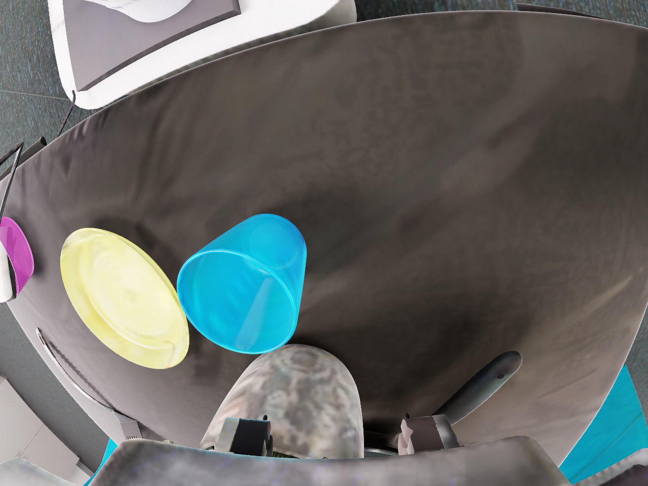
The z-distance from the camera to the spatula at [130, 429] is 47 centimeters.
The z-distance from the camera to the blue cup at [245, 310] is 23 centimeters.
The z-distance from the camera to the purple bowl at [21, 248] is 29 centimeters.
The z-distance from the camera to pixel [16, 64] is 72 centimeters.
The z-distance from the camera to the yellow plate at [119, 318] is 33 centimeters.
